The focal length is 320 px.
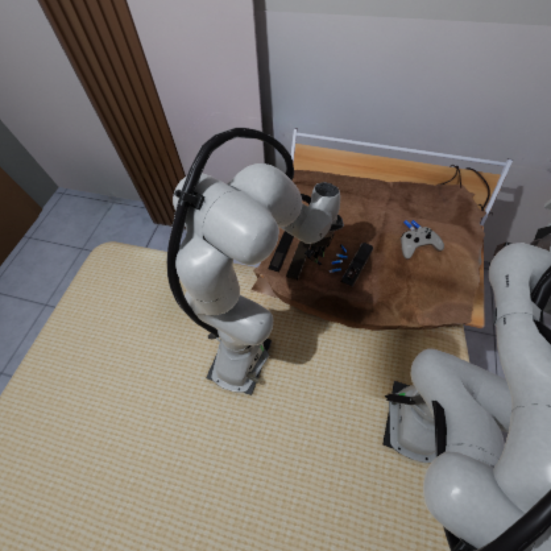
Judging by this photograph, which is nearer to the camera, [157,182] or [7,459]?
[7,459]

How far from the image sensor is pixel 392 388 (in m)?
1.05

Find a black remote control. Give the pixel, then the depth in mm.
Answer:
[363,256], 1218 mm

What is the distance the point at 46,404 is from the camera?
1091 millimetres

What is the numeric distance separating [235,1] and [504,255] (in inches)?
47.64

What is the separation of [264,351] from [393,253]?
60.8 centimetres

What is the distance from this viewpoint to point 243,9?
3.768 ft

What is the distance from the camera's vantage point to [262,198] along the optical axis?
589mm

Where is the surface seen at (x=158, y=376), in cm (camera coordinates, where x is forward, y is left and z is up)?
(111.9, 41.8, -36.4)

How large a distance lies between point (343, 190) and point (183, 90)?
0.85 metres

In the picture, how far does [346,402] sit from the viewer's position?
1039 mm

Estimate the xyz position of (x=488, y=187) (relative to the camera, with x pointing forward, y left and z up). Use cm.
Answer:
(123.4, -81.7, 33.4)

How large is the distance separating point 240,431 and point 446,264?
3.077 feet

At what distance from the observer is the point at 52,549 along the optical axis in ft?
2.90

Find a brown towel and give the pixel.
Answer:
(444, 291)

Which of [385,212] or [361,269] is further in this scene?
[385,212]

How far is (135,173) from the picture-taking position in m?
1.97

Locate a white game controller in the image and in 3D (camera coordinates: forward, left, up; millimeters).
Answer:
(431,239), at (1182, -579, 132)

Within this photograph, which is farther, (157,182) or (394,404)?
(157,182)

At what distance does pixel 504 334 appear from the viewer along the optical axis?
0.50 m
